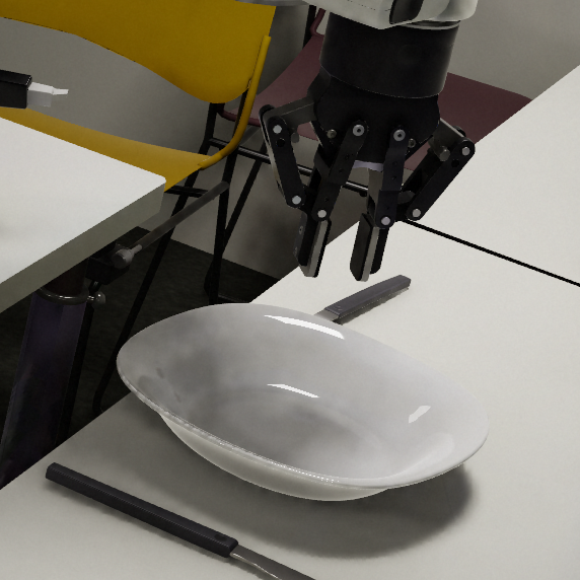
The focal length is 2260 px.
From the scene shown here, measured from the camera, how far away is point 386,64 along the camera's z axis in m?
1.287

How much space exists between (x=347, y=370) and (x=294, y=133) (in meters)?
0.176

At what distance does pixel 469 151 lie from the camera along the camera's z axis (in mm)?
1351

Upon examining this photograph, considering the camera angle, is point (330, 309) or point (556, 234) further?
point (556, 234)

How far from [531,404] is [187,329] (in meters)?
0.251

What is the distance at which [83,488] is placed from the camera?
1238 mm

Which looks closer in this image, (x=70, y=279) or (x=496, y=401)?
(x=496, y=401)

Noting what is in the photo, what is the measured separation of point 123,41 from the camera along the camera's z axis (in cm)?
265.4

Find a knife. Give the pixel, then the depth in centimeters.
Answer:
(222, 545), 121.5 centimeters

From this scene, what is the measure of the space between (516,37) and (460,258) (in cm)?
159.7

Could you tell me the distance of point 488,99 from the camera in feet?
10.147

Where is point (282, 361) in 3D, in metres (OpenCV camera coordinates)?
(-0.005, 0.045, 1.422)

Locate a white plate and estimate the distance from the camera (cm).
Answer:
(275, 378), 141.6 cm

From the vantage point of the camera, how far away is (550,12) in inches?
126.99

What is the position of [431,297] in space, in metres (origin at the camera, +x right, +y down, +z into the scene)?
(0.101, 0.005, 1.621)

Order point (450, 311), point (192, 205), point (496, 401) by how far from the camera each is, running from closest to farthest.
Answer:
point (496, 401)
point (450, 311)
point (192, 205)

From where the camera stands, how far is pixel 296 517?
1279mm

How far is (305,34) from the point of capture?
319.3 centimetres

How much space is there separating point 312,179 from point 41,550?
0.302 meters
